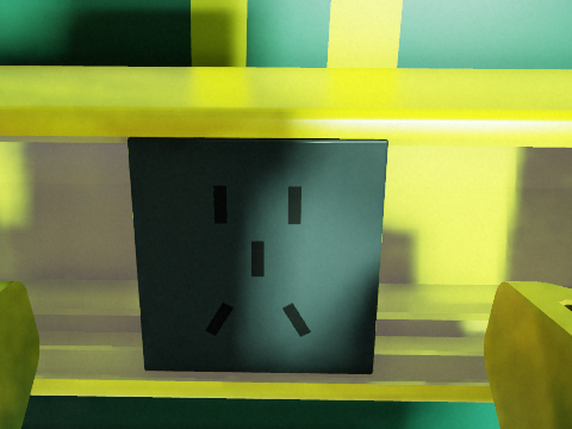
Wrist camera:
Q: Check: pixel column 424, row 191 nearer than 10 inches to camera?
A) Yes
B) No
A: A)
Q: How far back from the lens is pixel column 250, row 147?
A) 4.2 inches
B) 2.1 inches
C) 8.5 inches
A: A)
Q: Tell me how much more distant pixel column 273, row 78 is than pixel column 182, row 222. Use inches.
A: 0.8 inches.
